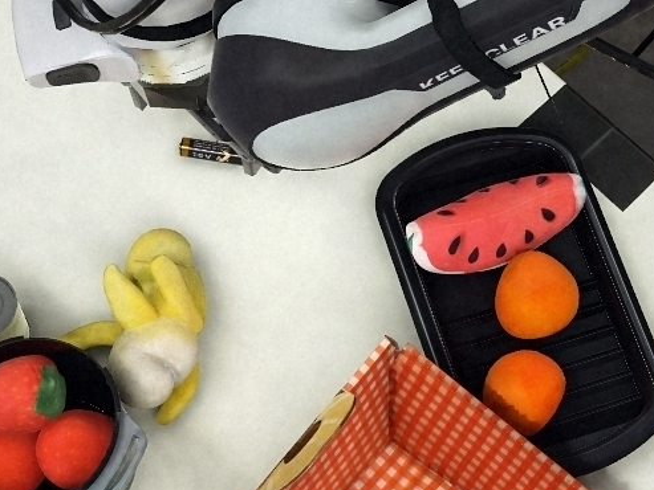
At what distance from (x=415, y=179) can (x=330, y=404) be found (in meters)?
0.213

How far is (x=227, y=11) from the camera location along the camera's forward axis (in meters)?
0.774

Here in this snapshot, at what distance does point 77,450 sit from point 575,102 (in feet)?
1.469

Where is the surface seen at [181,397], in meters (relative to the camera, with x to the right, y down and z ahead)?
(-0.096, 0.101, 1.029)

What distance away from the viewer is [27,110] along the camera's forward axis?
112.5 centimetres

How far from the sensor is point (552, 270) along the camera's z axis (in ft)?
3.410

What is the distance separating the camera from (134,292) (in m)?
1.008

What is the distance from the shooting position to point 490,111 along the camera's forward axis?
3.726 ft

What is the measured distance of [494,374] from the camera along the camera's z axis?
3.358 ft

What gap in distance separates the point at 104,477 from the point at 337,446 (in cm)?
14.4

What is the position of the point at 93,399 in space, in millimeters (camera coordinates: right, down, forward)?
(-153, 102, 1033)

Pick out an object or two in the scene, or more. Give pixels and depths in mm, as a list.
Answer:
- yellow toy banana (141, 331): 1008 mm
- orange fruit (518, 388): 1003 mm
- red toy watermelon slice (515, 229): 1048 mm

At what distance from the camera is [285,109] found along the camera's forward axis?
74.2cm

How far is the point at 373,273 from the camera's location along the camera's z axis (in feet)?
3.559
